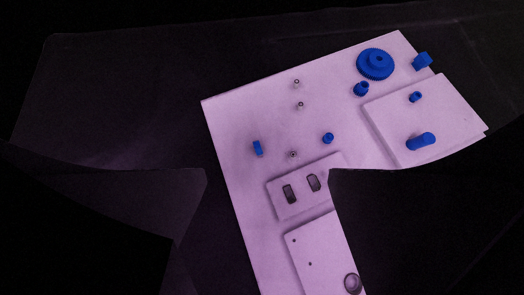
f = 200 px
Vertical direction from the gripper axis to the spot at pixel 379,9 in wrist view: up
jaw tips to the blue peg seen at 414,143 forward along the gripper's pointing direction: 13 cm
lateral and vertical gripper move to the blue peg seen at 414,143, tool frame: 19 cm to the right, 7 cm down
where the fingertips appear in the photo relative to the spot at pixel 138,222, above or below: above
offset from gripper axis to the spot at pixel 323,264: 6 cm to the right, 18 cm down
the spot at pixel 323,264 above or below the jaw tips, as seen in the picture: below
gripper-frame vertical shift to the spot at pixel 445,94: 3 cm down
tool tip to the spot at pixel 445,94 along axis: 20 cm
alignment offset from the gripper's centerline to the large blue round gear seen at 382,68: 18 cm to the right, 0 cm up
